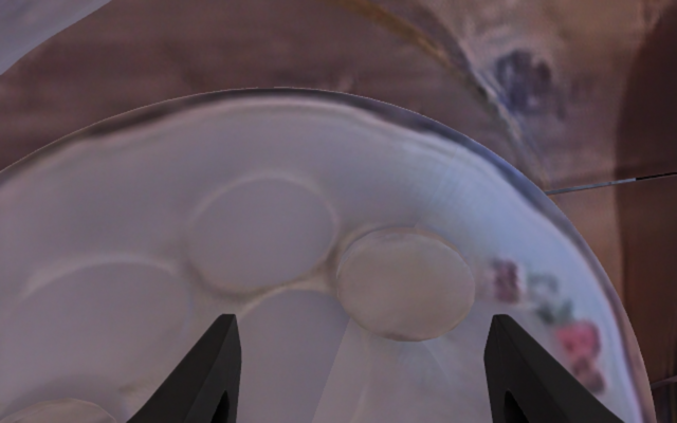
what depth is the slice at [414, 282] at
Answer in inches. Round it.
6
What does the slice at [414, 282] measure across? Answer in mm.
41
